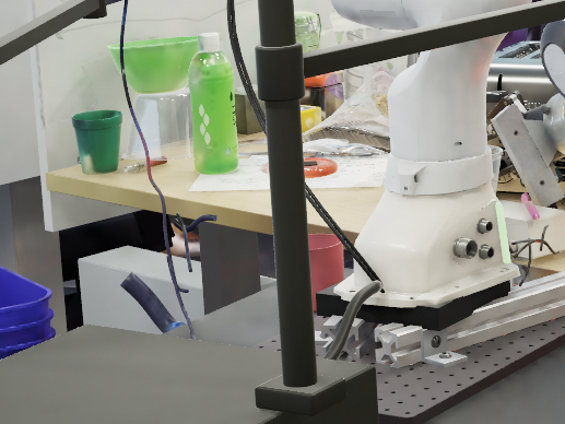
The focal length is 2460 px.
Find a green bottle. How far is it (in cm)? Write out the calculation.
Location: (206, 112)
Opposite edges: (208, 32), (217, 174)
Size in pixels = sqrt((217 - 208)^2 + (174 - 32)^2) = 142 px
Real size: about 21.2 cm
Depth = focal length * real size / size in pixels = 2460 * 21.2 / 142 = 367.3 cm
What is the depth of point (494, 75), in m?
3.411
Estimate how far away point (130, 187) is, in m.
3.636
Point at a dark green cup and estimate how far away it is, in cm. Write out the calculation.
Location: (95, 148)
Opposite edges: (77, 144), (120, 140)
Size in pixels = sqrt((120 - 77)^2 + (144 - 140)^2) = 43 px
Real size: about 6.4 cm
Depth = focal length * real size / size in pixels = 2460 * 6.4 / 43 = 366.1 cm
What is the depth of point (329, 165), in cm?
365.5
